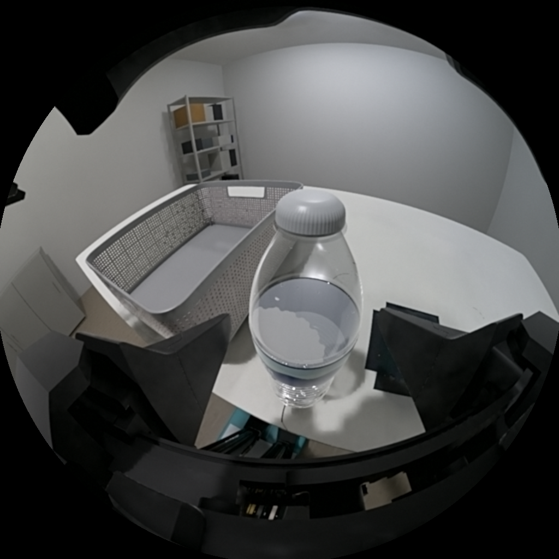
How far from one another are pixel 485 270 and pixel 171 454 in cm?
64.8

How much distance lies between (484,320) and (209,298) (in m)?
0.462

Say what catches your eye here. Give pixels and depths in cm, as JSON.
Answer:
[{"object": "clear water bottle", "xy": [301, 348], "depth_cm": 8.0}, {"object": "grey container", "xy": [199, 291], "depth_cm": 15.6}]

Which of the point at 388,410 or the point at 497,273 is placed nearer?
the point at 388,410

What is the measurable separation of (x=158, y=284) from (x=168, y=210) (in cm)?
17.2

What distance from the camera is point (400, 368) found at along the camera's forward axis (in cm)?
7.8

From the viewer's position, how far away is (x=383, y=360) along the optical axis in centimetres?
21.3

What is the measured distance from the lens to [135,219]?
0.310 meters

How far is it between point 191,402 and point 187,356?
0.020 m

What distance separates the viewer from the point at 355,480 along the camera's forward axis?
0.018 meters

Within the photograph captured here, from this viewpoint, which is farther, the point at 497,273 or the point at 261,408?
the point at 497,273

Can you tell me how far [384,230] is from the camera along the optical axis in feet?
1.484

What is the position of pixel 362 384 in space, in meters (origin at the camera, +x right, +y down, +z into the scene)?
(0.099, 0.124, 0.195)

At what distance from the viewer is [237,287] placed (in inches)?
8.81

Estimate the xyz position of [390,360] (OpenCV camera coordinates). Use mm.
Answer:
(144, 105, 210)

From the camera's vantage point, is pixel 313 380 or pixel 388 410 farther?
pixel 388 410

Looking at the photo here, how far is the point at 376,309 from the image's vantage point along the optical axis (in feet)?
0.898

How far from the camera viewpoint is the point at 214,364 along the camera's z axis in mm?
82
